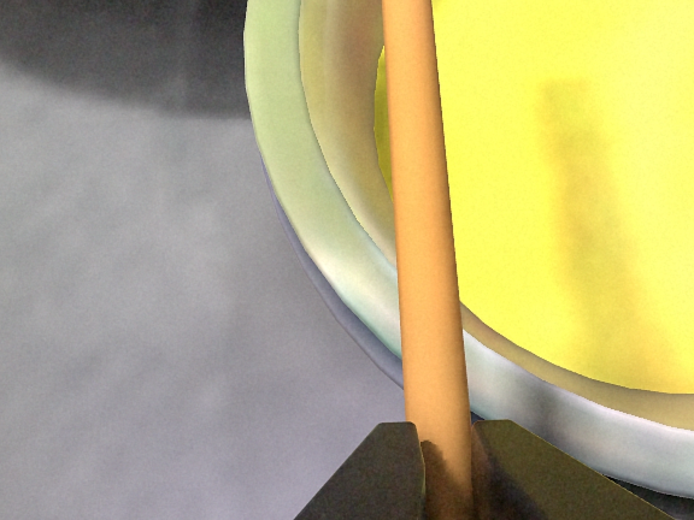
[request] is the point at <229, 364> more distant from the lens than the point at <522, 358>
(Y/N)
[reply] Y.
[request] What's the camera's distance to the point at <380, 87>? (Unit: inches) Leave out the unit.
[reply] 8.4
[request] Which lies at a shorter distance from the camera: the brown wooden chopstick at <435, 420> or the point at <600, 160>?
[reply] brown wooden chopstick at <435, 420>
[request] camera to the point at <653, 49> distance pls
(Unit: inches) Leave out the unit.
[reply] 8.6
